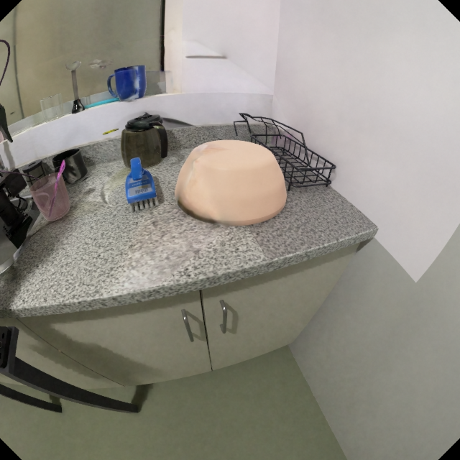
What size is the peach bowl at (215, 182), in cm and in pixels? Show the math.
Actual size ≈ 22.9 cm
Opposite edges: (176, 183), (284, 183)
Size in the image = 284 − 176 = 108 px
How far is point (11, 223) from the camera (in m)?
0.385
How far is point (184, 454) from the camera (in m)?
0.552
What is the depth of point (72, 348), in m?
0.380
